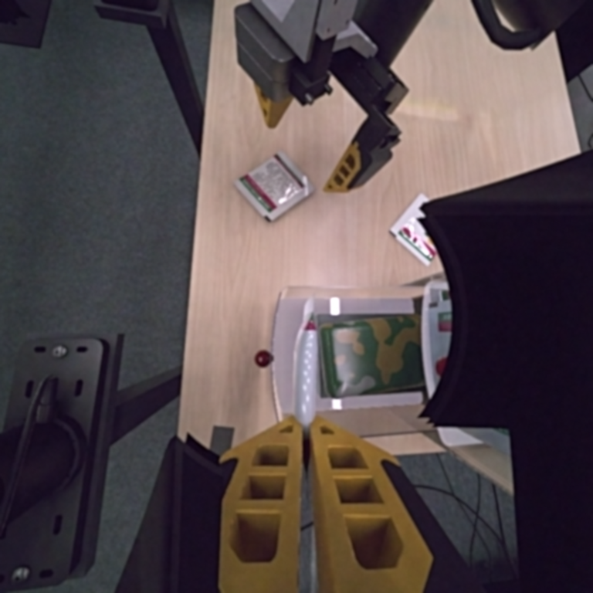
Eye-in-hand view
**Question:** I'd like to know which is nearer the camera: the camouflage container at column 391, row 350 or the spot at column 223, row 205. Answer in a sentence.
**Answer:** The camouflage container at column 391, row 350 is nearer the lens.

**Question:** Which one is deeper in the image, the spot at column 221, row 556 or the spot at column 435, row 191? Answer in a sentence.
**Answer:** That would be the spot at column 435, row 191.

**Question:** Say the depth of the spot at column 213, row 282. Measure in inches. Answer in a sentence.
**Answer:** Its depth is about 9.9 inches.

